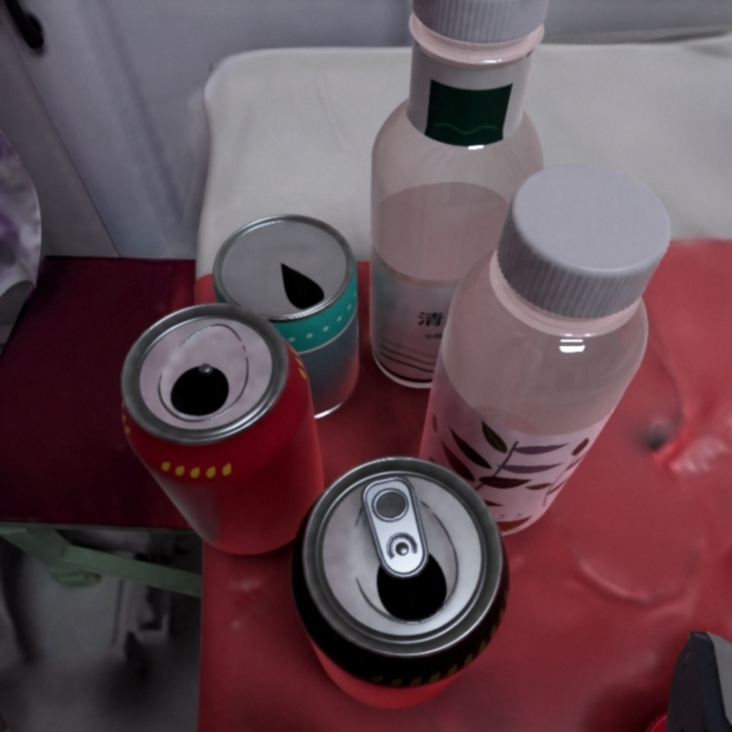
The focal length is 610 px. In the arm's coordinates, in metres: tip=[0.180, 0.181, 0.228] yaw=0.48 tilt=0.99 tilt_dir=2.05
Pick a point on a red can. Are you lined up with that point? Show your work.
Red can: pixel (357, 558)
Going straight down, the gripper lands at: (352, 710)
Gap right in the image ≈ 0.003 m
Gap up in the image ≈ 0.032 m
Image right, in the arm's axes = (cos(yaw), sin(yaw)) = (cos(0.48), sin(0.48)) = (0.887, 0.462)
Image up, in the arm's axes = (-sin(yaw), cos(yaw)) = (-0.462, 0.887)
Move = gap right * image right + gap up * image up = 0.003 * (0.887, 0.462) + 0.032 * (-0.462, 0.887) = (-0.012, 0.030) m
Target = tip + move = (0.180, 0.181) + (-0.012, 0.030) = (0.168, 0.211) m
Length of the move = sqrt((-0.012)^2 + 0.030^2) = 0.032 m
Lined up (within 0.02 m)? 0.032 >= 0.02, so no
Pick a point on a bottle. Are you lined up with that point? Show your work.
Bottle: pixel (491, 373)
Going straight down, the gripper lands at: (352, 710)
Gap right in the image ≈ 0.043 m
Gap up in the image ≈ 0.081 m
Image right, in the arm's axes = (cos(yaw), sin(yaw)) = (cos(0.48), sin(0.48)) = (0.887, 0.462)
Image up, in the arm's axes = (-sin(yaw), cos(yaw)) = (-0.462, 0.887)
Move = gap right * image right + gap up * image up = 0.043 * (0.887, 0.462) + 0.081 * (-0.462, 0.887) = (0.001, 0.092) m
Target = tip + move = (0.180, 0.181) + (0.001, 0.092) = (0.181, 0.273) m
Length of the move = sqrt(0.001^2 + 0.092^2) = 0.092 m
Lined up (within 0.02 m)? 0.092 >= 0.02, so no
